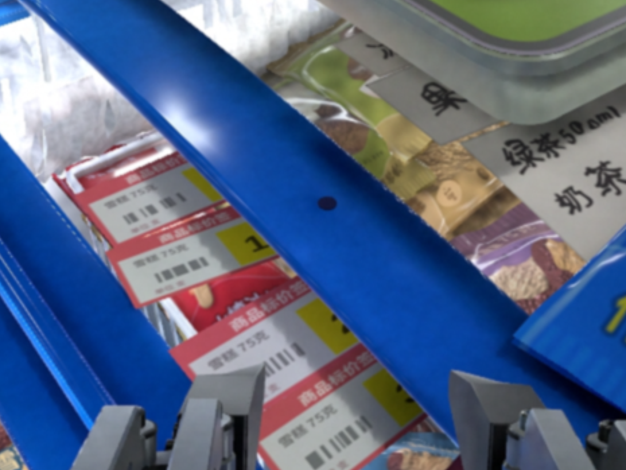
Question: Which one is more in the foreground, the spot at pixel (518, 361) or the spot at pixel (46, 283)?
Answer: the spot at pixel (518, 361)

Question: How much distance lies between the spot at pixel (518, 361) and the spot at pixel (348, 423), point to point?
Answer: 5.4 centimeters

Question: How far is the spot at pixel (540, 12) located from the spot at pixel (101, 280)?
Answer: 17.4 centimeters

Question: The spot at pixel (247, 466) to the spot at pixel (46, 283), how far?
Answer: 17.5 centimeters

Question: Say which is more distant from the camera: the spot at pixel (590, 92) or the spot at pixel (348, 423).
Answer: the spot at pixel (590, 92)

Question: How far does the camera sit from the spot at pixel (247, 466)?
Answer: 17.6 centimeters

